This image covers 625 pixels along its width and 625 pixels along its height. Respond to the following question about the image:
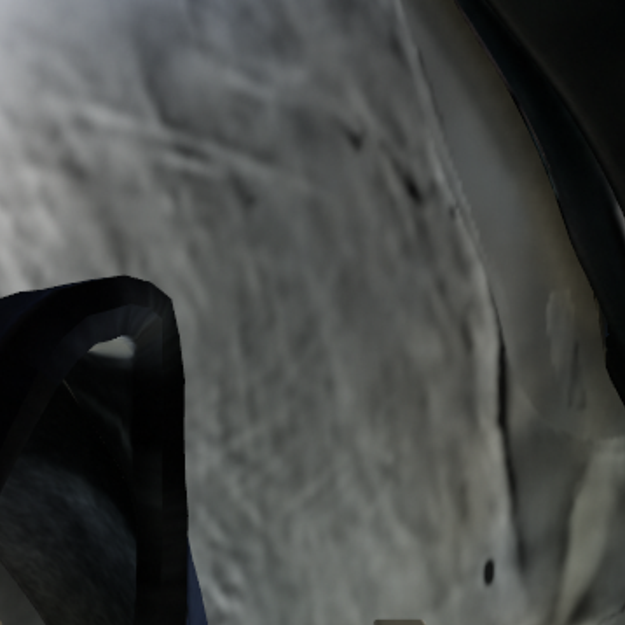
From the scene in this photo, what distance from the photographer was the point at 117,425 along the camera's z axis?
0.129 meters

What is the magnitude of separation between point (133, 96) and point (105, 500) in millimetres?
69

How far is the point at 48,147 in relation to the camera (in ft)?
0.654

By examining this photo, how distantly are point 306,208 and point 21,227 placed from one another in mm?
56

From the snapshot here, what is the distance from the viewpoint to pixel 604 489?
292 mm

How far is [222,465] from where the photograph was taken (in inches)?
8.95

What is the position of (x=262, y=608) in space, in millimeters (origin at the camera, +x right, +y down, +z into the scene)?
(-9, 53, 236)

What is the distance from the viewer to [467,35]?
0.828 ft

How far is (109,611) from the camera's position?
188mm

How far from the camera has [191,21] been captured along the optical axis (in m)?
0.213

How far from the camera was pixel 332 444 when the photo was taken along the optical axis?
0.795 feet

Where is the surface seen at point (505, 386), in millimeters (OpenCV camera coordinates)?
(39, 15, 269)

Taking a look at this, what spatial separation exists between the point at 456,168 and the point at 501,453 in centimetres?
6.0

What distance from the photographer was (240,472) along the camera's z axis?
0.230 meters

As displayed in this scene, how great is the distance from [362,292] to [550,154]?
0.051 m

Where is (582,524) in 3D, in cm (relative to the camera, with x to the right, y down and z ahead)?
(5.8, 4.5, 28.9)

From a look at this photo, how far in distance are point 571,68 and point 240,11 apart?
0.065 metres
